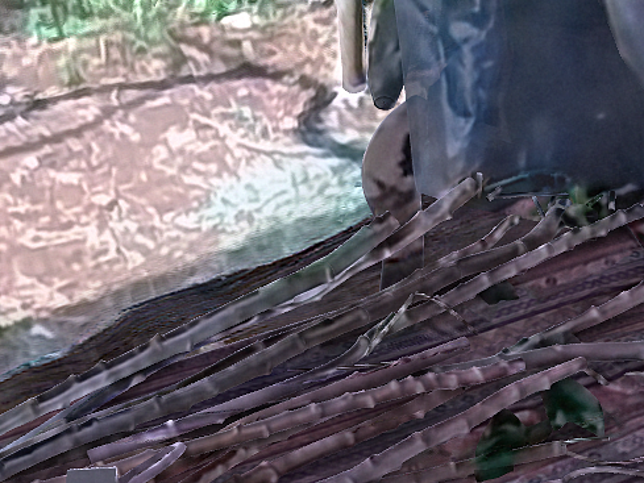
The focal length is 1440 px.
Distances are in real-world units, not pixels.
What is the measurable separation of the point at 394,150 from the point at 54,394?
0.659 metres

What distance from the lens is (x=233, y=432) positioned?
130.1 cm

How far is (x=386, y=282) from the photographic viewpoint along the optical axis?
1736mm

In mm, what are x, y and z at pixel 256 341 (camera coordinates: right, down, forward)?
(-67, 103, 1482)

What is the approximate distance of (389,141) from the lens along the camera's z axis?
185.4cm

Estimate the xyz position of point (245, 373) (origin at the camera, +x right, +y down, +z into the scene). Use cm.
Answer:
(-7.4, 12.8, 140.5)

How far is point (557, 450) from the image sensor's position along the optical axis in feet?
4.459

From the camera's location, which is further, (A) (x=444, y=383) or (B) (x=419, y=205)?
(B) (x=419, y=205)

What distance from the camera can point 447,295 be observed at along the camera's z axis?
1.520 meters

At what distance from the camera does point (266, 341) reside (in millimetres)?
1484

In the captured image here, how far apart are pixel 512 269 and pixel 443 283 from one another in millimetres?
83

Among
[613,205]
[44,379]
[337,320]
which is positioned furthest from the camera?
[44,379]

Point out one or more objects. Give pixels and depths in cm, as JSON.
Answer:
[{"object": "long stem", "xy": [370, 309], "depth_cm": 149.1}]

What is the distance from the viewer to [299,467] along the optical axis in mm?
1354

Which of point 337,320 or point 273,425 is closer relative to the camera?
point 273,425

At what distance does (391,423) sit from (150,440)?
23.0 cm

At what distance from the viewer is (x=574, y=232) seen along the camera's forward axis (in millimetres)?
1625

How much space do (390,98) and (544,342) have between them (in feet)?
1.866
